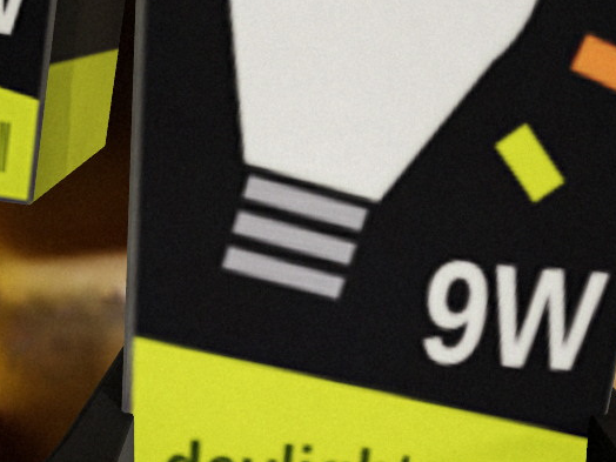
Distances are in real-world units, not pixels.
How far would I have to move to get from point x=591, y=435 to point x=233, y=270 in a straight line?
about 4.8 cm
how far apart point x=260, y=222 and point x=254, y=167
about 0.6 cm
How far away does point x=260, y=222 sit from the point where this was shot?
about 9.0 cm
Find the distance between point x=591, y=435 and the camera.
about 9.7 cm
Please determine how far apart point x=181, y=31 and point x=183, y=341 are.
about 3.6 cm
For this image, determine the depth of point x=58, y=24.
about 12.0 cm
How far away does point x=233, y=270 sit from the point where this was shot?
about 9.2 cm
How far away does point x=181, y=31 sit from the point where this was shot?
about 8.5 cm
